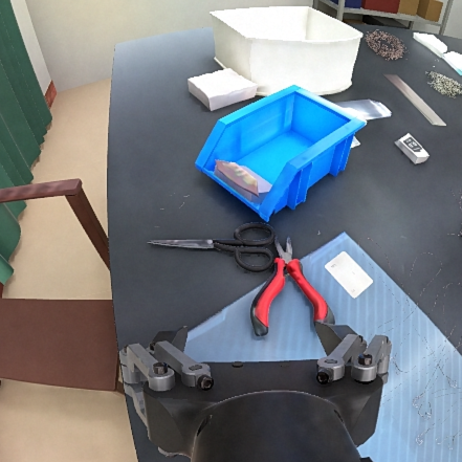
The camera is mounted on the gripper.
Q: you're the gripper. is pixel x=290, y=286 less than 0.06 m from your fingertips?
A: No.
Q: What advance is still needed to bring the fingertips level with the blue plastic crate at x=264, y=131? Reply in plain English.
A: Close to 0.228 m.
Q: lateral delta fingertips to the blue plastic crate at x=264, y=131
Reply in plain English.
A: It's 0.029 m to the right.
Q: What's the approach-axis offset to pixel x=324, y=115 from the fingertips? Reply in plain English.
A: I'd say 0.205 m.
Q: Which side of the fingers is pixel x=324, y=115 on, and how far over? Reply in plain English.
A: Just about 0.111 m to the right.
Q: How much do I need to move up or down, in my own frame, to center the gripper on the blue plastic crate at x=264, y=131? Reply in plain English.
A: 0.205 m up relative to the gripper axis.
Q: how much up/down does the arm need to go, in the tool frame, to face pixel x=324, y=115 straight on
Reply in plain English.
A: Shift 0.226 m up to line up.
